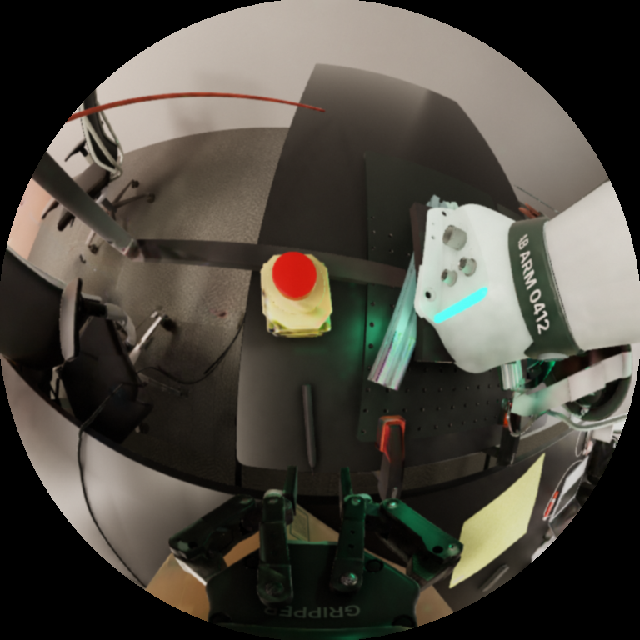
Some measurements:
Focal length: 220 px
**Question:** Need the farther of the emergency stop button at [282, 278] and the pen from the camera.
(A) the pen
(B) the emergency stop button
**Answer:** A

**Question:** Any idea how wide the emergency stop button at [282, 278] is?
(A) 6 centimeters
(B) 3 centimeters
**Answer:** A

